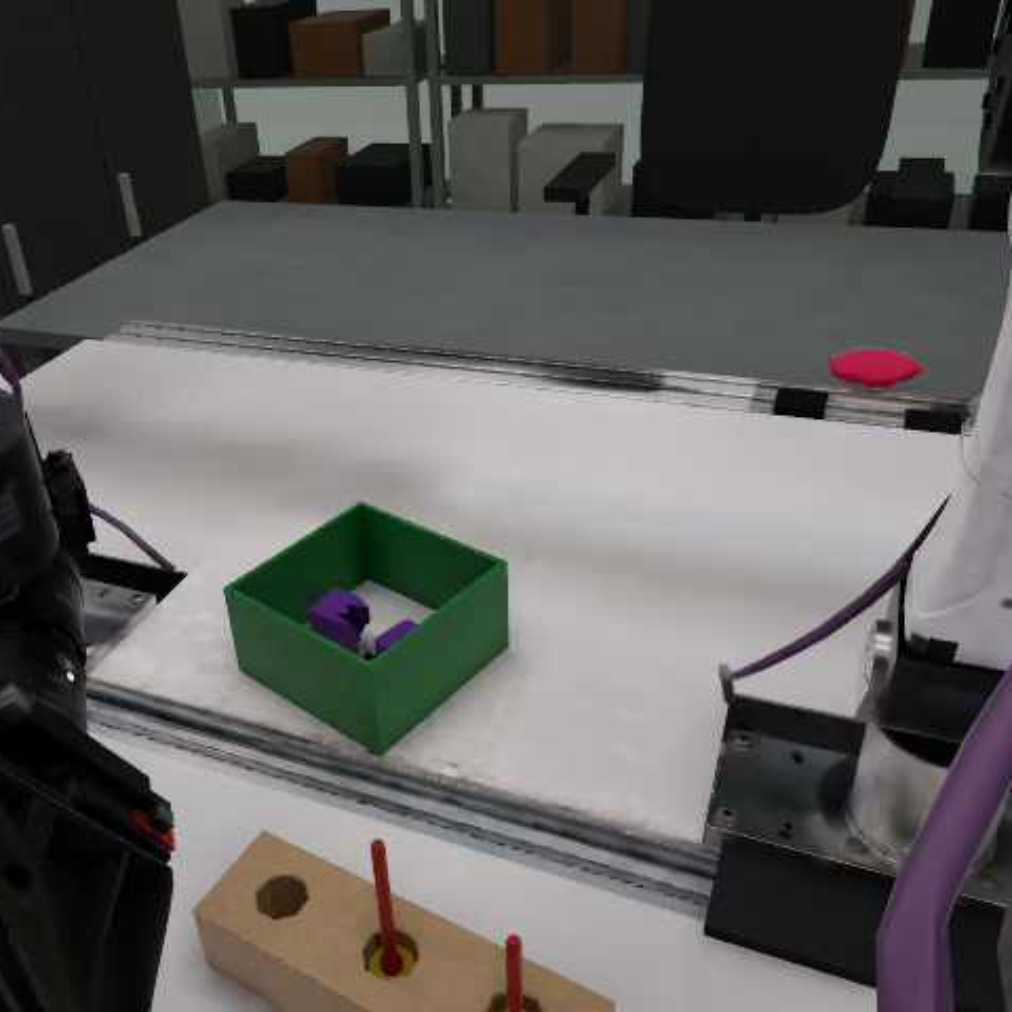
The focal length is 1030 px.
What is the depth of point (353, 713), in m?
0.62
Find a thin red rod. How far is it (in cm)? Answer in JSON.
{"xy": [382, 962], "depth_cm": 46.7}
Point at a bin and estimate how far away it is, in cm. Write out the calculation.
Position in the image: (407, 559)
Endpoints: (278, 693), (456, 539)
Size in the image = √((456 - 278)² + (693 - 539)²) = 235 px
Actual size ≈ 15.4 cm
Distance from the camera = focal length · actual size / size in the image = 1030 · 15.4 / 235 = 67.5 cm
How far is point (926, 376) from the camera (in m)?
1.05
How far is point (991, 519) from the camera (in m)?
0.38
